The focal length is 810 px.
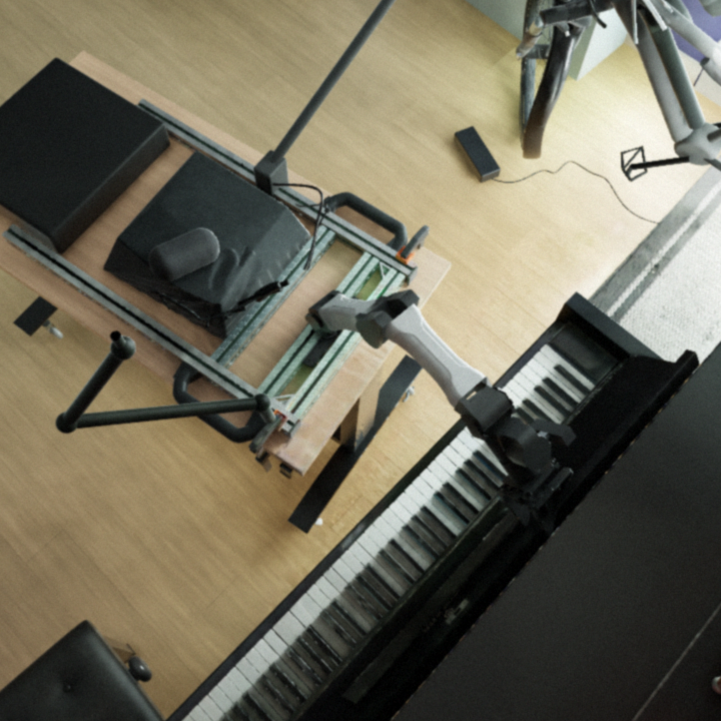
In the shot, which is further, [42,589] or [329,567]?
[42,589]

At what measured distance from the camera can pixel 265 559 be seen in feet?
7.824

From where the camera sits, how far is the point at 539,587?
1082mm

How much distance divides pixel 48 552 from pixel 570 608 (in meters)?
1.795

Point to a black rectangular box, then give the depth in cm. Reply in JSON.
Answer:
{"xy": [65, 127], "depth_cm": 195.4}

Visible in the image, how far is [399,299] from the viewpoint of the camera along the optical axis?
1.410 meters

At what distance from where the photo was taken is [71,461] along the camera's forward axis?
2.502 metres

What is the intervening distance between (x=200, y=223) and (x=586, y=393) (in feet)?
3.017

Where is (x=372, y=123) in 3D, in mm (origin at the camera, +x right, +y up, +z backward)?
(47, 884, -3020)

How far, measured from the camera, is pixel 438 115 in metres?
3.035

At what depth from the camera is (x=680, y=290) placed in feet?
8.965

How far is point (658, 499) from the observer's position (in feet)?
3.706

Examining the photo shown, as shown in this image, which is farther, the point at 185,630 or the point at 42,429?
the point at 42,429

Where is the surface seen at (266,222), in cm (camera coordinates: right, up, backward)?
(-21.1, 30.9, -181.2)

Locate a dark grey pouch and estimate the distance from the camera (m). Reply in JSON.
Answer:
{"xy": [195, 250], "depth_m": 1.624}

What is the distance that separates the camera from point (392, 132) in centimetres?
300.3

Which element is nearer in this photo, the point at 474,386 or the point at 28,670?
the point at 474,386

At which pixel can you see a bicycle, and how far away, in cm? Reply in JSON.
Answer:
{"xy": [673, 100], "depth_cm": 244.8}

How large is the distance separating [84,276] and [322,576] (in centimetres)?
86.2

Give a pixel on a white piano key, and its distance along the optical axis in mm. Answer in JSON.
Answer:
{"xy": [224, 703], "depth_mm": 1537}

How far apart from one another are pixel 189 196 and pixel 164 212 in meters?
0.079
